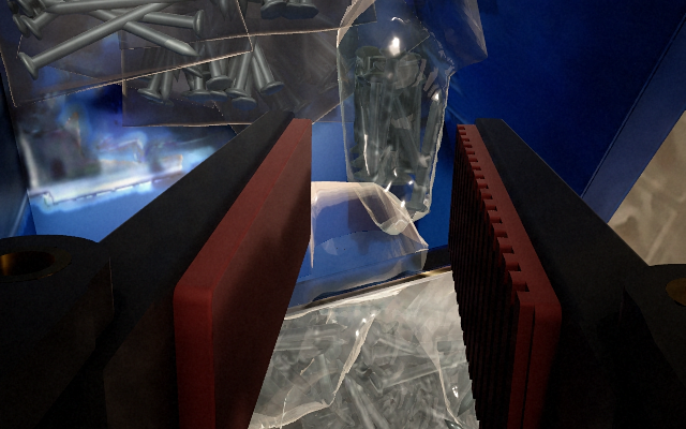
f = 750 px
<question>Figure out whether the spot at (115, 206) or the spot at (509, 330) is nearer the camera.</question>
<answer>the spot at (509, 330)</answer>
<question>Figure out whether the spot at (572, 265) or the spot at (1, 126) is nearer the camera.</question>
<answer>the spot at (572, 265)</answer>
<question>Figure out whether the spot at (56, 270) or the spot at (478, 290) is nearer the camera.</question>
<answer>the spot at (56, 270)</answer>
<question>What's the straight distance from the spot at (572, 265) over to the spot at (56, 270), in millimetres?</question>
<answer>40 mm</answer>
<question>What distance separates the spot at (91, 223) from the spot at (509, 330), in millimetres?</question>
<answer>185 mm</answer>
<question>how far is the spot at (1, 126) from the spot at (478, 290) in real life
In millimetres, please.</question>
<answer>175 mm</answer>
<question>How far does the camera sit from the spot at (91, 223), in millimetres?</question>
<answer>224 mm</answer>
